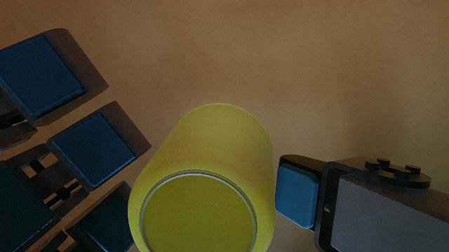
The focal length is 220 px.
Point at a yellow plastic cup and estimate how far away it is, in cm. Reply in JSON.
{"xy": [209, 184], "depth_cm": 7.7}
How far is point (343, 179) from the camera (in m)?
0.07
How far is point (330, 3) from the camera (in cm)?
20.1
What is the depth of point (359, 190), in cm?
6.9
